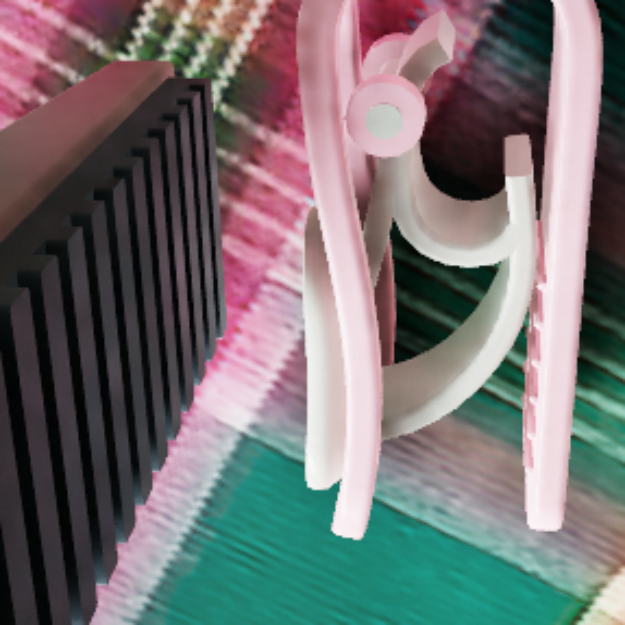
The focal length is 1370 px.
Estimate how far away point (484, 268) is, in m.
0.120
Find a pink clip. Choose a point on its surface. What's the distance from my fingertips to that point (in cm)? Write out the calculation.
Where the fingertips would meet: at (451, 210), depth ≈ 10.1 cm
Pink clip: at (340, 323), depth ≈ 10.1 cm
Forward = object depth − fingertip depth = 10.1 − 10.1 = 0.0 cm
Right of the fingertips ≈ -0.8 cm
Down from the fingertips ≈ 0.8 cm
Straight-line distance = √(forward² + right² + down²) = √(0.0² + (-0.8)² + 0.8²) = 1.1 cm
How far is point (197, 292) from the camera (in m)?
0.093
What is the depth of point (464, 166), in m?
0.116
